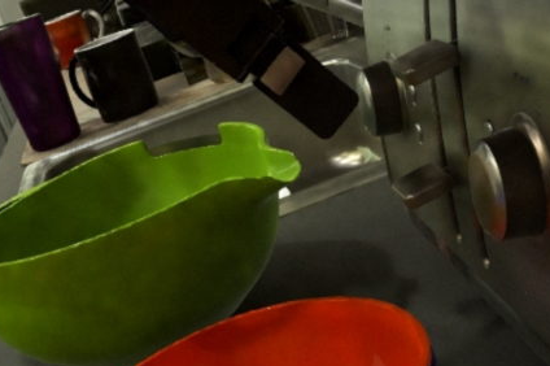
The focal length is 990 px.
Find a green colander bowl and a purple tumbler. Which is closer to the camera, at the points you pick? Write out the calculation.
Green colander bowl: pixel (122, 229), depth ≈ 46.1 cm
Purple tumbler: pixel (44, 125), depth ≈ 123.0 cm
Compare the depths: 46.1 < 123.0
Closer to the camera: green colander bowl
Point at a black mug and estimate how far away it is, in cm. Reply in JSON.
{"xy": [122, 77], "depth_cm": 124.2}
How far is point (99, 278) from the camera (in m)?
0.466
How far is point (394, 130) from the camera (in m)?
0.466
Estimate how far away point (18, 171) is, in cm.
120.3
